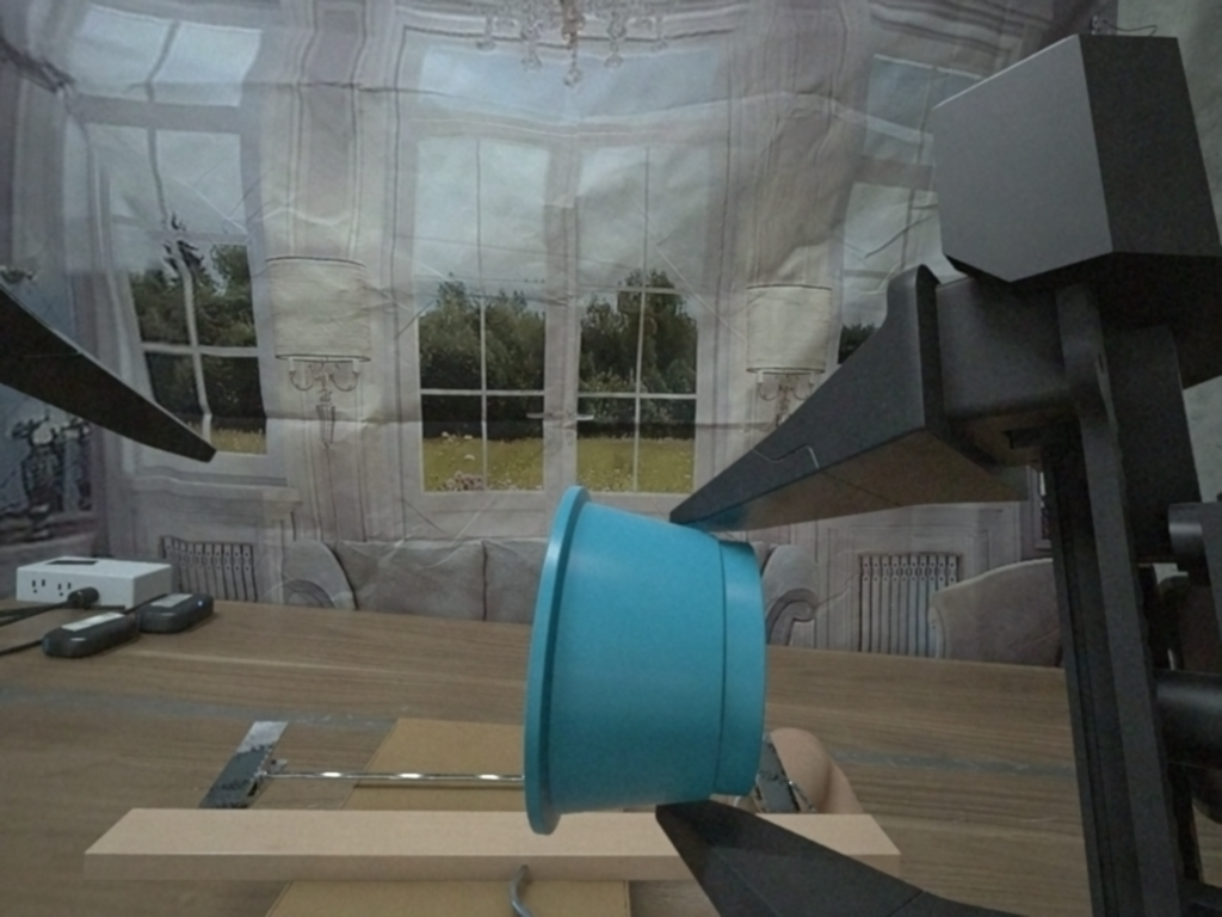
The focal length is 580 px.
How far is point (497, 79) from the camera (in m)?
0.682
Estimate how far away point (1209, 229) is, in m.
0.070
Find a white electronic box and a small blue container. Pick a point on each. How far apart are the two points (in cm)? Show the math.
White electronic box: at (71, 584), depth: about 68.8 cm
Small blue container: at (629, 707), depth: about 10.4 cm
Gap in the image plane: about 65.7 cm
Depth gap = 68.8 - 10.4 = 58.4 cm
Straight-line distance = sqrt(gap in the image plane^2 + depth gap^2) = sqrt(65.7^2 + 58.4^2) = 87.9 cm
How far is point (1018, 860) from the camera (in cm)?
37.9
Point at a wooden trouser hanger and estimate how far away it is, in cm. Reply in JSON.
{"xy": [388, 853], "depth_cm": 24.6}
